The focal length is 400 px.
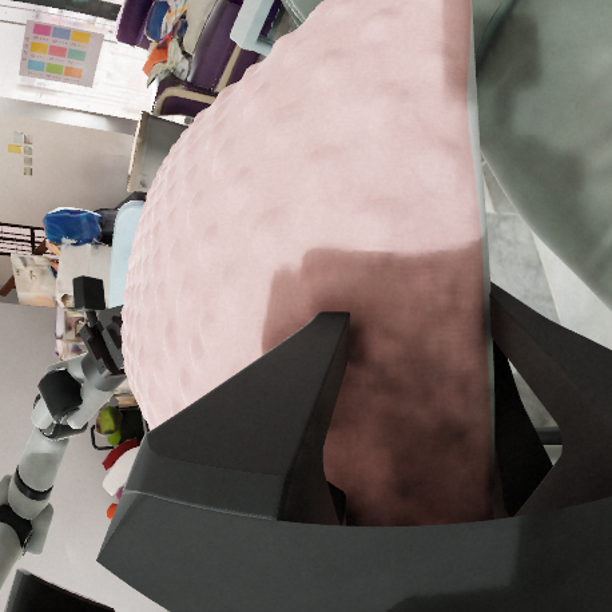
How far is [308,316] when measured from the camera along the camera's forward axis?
0.084 m

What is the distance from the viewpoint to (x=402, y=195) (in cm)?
7.9

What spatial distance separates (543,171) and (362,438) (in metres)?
0.210

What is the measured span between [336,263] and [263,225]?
2.1 centimetres

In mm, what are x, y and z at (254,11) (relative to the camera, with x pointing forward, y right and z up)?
(1179, -242, 1058)

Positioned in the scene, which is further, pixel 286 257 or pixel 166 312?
pixel 166 312

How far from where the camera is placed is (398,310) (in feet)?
0.259

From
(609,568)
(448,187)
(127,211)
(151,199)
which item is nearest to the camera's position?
(609,568)

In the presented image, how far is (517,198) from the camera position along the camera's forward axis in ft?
0.816

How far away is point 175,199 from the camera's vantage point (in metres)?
0.155

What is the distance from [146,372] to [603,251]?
0.247 m

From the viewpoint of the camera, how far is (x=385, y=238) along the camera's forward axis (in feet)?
0.256

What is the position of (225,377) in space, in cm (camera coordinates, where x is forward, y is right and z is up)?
(10.6, -2.2, -1.9)

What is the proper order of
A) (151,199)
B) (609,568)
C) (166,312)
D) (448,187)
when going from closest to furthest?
1. (609,568)
2. (448,187)
3. (166,312)
4. (151,199)

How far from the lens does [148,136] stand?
66.93 inches

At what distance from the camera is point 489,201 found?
0.719m

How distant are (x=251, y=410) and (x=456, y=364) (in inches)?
1.86

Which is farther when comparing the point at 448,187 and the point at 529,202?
the point at 529,202

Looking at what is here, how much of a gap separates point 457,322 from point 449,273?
0.035ft

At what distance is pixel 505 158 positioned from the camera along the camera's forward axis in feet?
0.769

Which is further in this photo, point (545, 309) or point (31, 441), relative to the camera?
point (545, 309)

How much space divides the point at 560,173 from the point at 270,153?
0.613 feet

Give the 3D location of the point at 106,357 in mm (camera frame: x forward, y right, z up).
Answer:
(416, -226, -66)
